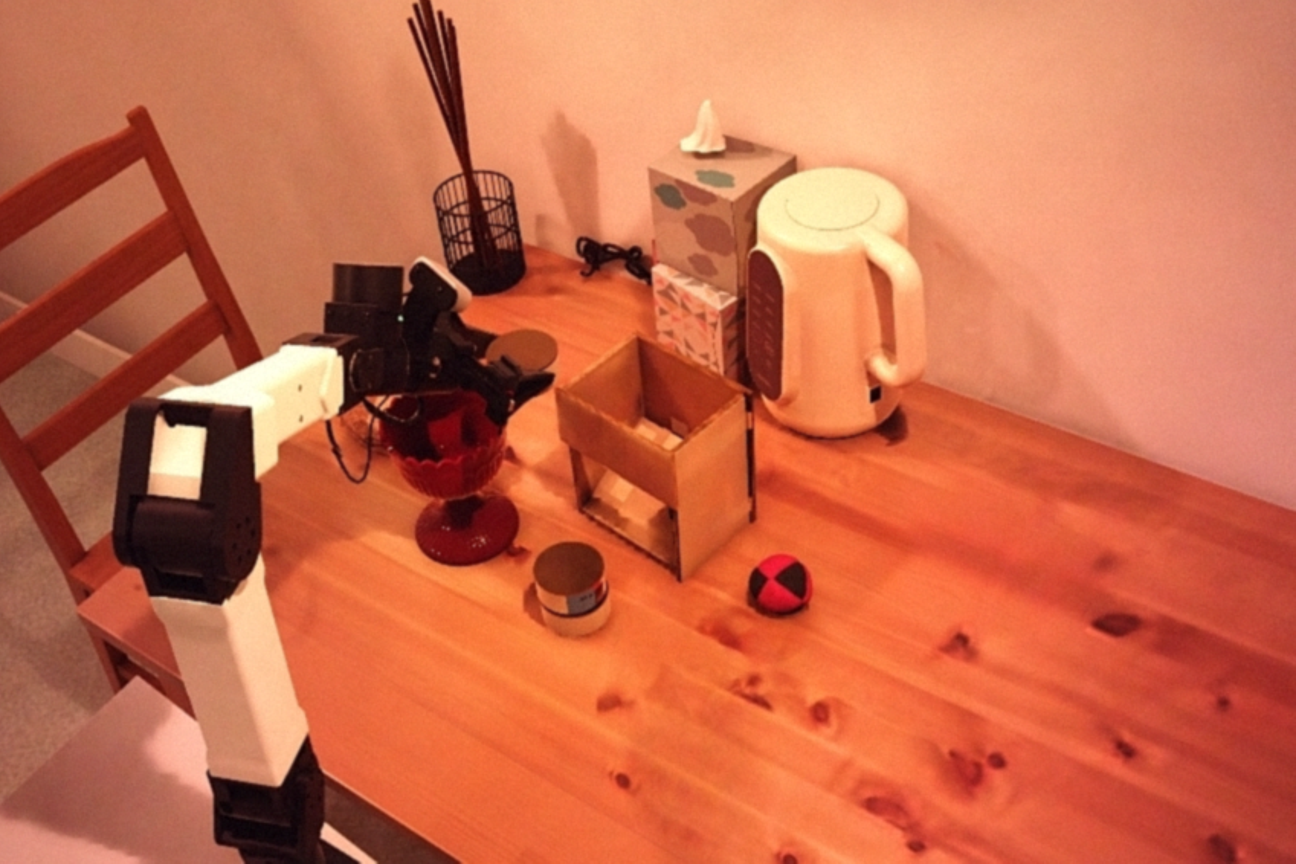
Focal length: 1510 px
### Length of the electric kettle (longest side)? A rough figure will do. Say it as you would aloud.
twenty-eight centimetres

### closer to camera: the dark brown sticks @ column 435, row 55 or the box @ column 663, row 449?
the box

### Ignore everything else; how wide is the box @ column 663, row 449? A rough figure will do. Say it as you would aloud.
twenty-four centimetres

